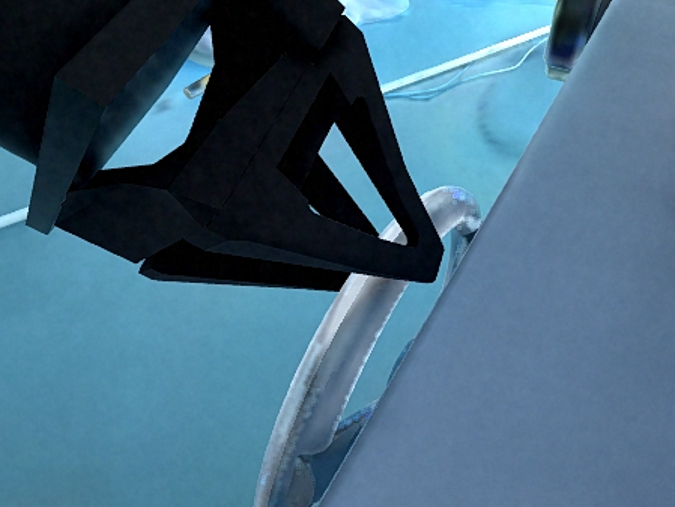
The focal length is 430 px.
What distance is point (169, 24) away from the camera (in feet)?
0.214

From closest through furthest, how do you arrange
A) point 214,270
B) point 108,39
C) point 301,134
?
point 108,39 < point 301,134 < point 214,270

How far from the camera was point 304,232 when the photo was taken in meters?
0.099

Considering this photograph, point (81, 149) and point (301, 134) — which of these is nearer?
point (81, 149)

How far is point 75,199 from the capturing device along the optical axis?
0.343 ft

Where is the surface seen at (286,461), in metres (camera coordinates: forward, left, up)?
(0.131, 0.013, -0.060)

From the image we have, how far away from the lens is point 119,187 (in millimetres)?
99

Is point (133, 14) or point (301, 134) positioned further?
point (301, 134)

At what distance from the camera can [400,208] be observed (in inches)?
5.21

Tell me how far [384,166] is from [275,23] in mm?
48

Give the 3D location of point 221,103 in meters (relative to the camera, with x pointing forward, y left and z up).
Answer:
(0.129, 0.032, 0.044)

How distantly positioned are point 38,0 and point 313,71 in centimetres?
4.8

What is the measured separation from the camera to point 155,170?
90 mm

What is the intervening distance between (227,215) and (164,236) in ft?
0.089

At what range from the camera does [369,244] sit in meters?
0.119

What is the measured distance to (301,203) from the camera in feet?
0.319

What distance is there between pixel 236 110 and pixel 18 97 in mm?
37

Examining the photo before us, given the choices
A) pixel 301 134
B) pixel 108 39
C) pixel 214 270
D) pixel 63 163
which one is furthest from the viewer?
pixel 214 270

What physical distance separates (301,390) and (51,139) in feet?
0.283

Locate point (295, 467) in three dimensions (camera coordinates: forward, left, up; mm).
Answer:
(130, 10, -61)

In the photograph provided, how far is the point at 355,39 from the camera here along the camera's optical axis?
109mm

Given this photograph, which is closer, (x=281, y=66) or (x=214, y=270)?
(x=281, y=66)

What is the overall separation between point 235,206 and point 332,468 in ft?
0.286
